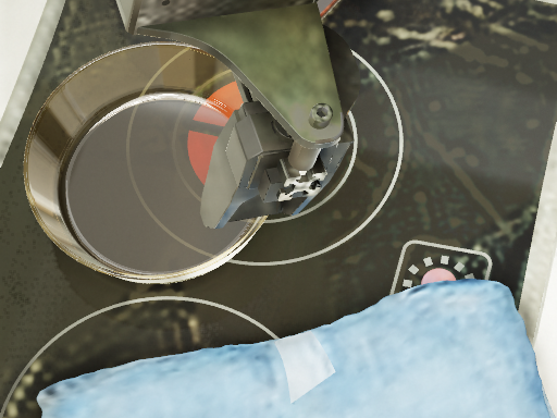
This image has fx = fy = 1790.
Prompt: Let me know the depth of pixel (x=424, y=370). (Unit: cm) Format: JSON
Response: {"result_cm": 56}

Prompt: 30 centimeters: is pixel (x=455, y=377) farther than that from the camera? Format: JSON
Response: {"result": true}

Prompt: Find the distance between pixel (x=455, y=377) and pixel (x=350, y=255). (Unit: cm) Format: JSON
Response: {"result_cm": 6}

Prompt: What's the length of the vector from pixel (x=25, y=290) to pixel (x=262, y=373) (cm)? Format: JSON
Response: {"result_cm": 9}

Prompt: Could you check if pixel (x=262, y=373) is closer to the camera than 98 centimeters? Format: JSON
Response: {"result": true}

Prompt: Is pixel (x=350, y=255) at less than 90 centimeters from the camera? Format: JSON
Response: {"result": true}

